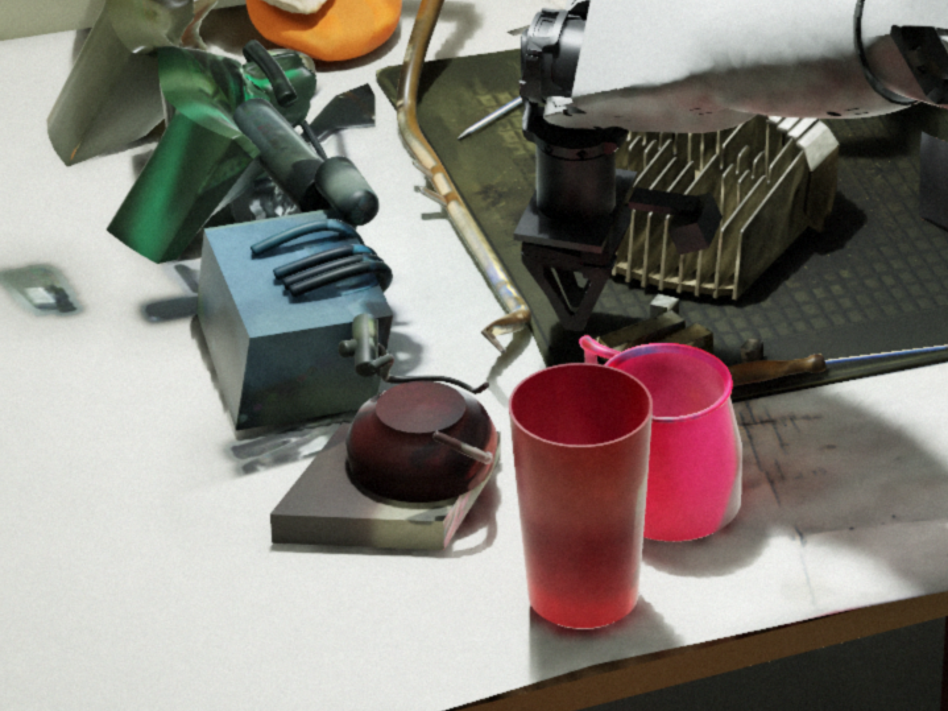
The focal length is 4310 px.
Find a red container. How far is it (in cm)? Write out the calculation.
Location: (584, 566)
Edge pixels: (580, 362), (580, 628)
Apparent size = 628 - 362 = 266 px
Real size: about 18.1 cm
Distance = focal length * real size / apparent size = 4310 * 18.1 / 266 = 293.3 cm
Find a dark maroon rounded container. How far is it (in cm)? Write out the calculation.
Location: (413, 500)
Edge pixels: (333, 433), (479, 492)
Apparent size = sqrt((479 - 333)^2 + (492 - 433)^2) = 157 px
Real size: about 11.5 cm
Distance = focal length * real size / apparent size = 4310 * 11.5 / 157 = 315.7 cm
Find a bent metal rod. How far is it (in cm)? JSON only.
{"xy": [406, 78], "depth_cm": 343.7}
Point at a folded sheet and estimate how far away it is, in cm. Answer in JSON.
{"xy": [936, 158], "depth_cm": 335.9}
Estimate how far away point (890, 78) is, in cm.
280.1
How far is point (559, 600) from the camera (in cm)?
292.5
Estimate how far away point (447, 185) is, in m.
3.35
